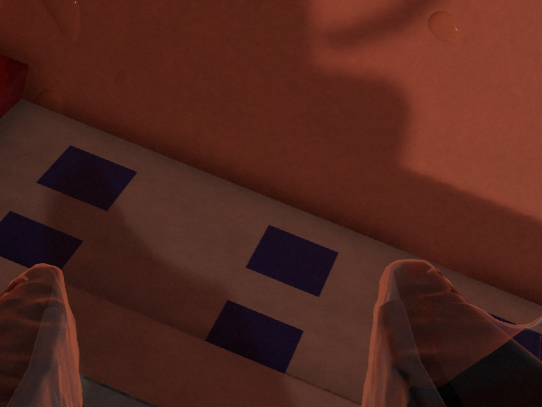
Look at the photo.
(1) Give me the range from the camera to pixel 161,362.
(A) 8.2 inches
(B) 3.9 inches
Solution: A
(2) hey which is further back, pixel 282,192 or pixel 280,368
(A) pixel 280,368
(B) pixel 282,192
Solution: B
(3) I want to know how far pixel 197,72 is from the camera.
(A) 7.2 inches
(B) 10.3 inches
(C) 3.6 inches
(D) 5.1 inches
Solution: B
(4) i need the depth for pixel 323,48
(A) 10.0 inches
(B) 1.7 inches
(C) 3.1 inches
(D) 5.5 inches
Solution: A
(5) Estimate how far pixel 136,122 lies from pixel 280,368 in the physical scene.
(A) 3.7 inches
(B) 2.6 inches
Solution: B
(6) How far is pixel 136,122 from where the picture was taken?
(A) 6.9 inches
(B) 4.5 inches
(C) 10.6 inches
Solution: C
